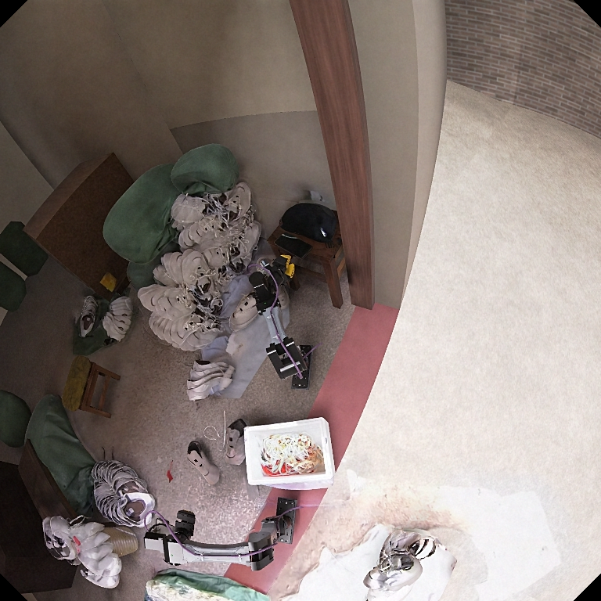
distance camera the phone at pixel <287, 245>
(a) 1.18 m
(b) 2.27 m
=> (a)
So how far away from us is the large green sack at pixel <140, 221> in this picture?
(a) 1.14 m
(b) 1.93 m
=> (a)
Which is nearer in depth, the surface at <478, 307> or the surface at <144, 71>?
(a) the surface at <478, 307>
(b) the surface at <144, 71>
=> (b)
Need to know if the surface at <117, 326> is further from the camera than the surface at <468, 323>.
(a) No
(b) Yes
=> (b)
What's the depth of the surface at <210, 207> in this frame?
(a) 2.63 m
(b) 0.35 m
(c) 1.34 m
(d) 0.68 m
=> (c)
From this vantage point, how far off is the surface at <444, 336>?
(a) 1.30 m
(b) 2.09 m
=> (a)
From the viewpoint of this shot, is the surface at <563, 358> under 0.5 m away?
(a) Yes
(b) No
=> (b)
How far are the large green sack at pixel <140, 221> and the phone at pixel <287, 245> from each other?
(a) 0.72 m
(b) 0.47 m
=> (a)
